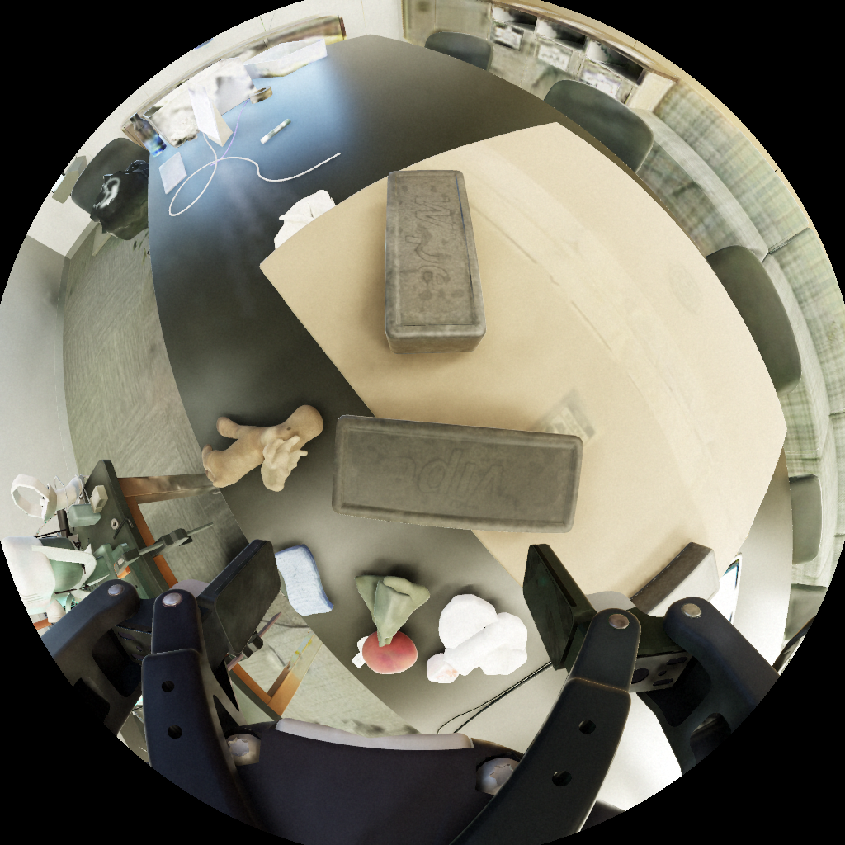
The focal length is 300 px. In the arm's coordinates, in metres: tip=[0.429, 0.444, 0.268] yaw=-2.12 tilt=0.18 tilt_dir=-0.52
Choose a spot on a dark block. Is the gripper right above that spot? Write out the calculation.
Dark block: at (457, 456)
Where the gripper would land: (417, 471)
Gap right in the image ≈ 0.024 m
Gap up in the image ≈ 0.035 m
Image right, in the arm's axes = (cos(yaw), sin(yaw)) = (cos(-2.12), sin(-2.12)) = (-0.522, -0.853)
Image up, in the arm's axes = (-sin(yaw), cos(yaw)) = (0.853, -0.522)
Move = gap right × image right + gap up × image up = 0.024 × (-0.522, -0.853) + 0.035 × (0.853, -0.522) = (0.017, -0.039) m
Target = tip + move = (0.429, 0.444) + (0.017, -0.039) = (0.446, 0.405) m
Length of the move = √(0.017² + (-0.039)²) = 0.043 m
Lined up (within 0.02 m)? 0.043 ≥ 0.02, so no
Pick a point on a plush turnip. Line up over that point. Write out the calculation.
Plush turnip: at (394, 592)
Where the gripper would land: (417, 471)
Gap right in the image ≈ -0.032 m
Gap up in the image ≈ -0.170 m
Image right, in the arm's axes = (cos(yaw), sin(yaw)) = (cos(-2.12), sin(-2.12)) = (-0.522, -0.853)
Image up, in the arm's axes = (-sin(yaw), cos(yaw)) = (0.853, -0.522)
Move = gap right × image right + gap up × image up = -0.032 × (-0.522, -0.853) + (-0.170) × (0.853, -0.522) = (-0.128, 0.116) m
Target = tip + move = (0.429, 0.444) + (-0.128, 0.116) = (0.301, 0.560) m
Length of the move = √((-0.128)² + 0.116²) = 0.173 m
Already lined up (within 0.02 m)? 0.173 ≥ 0.02, so no
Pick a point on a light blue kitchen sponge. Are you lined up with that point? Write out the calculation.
Light blue kitchen sponge: at (299, 568)
Where the gripper would land: (417, 471)
Gap right in the image ≈ -0.181 m
Gap up in the image ≈ -0.154 m
Image right, in the arm's axes = (cos(yaw), sin(yaw)) = (cos(-2.12), sin(-2.12)) = (-0.522, -0.853)
Image up, in the arm's axes = (-sin(yaw), cos(yaw)) = (0.853, -0.522)
Move = gap right × image right + gap up × image up = -0.181 × (-0.522, -0.853) + (-0.154) × (0.853, -0.522) = (-0.037, 0.235) m
Target = tip + move = (0.429, 0.444) + (-0.037, 0.235) = (0.392, 0.679) m
Length of the move = √((-0.037)² + 0.235²) = 0.238 m
Lined up (within 0.02 m)? 0.238 ≥ 0.02, so no
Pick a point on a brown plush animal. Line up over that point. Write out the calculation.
Brown plush animal: at (231, 460)
Where the gripper would land: (417, 471)
Gap right in the image ≈ -0.255 m
Gap up in the image ≈ 0.013 m
Image right, in the arm's axes = (cos(yaw), sin(yaw)) = (cos(-2.12), sin(-2.12)) = (-0.522, -0.853)
Image up, in the arm's axes = (-sin(yaw), cos(yaw)) = (0.853, -0.522)
Move = gap right × image right + gap up × image up = -0.255 × (-0.522, -0.853) + 0.013 × (0.853, -0.522) = (0.144, 0.211) m
Target = tip + move = (0.429, 0.444) + (0.144, 0.211) = (0.573, 0.655) m
Length of the move = √(0.144² + 0.211²) = 0.255 m
Already lined up (within 0.02 m)? 0.255 ≥ 0.02, so no
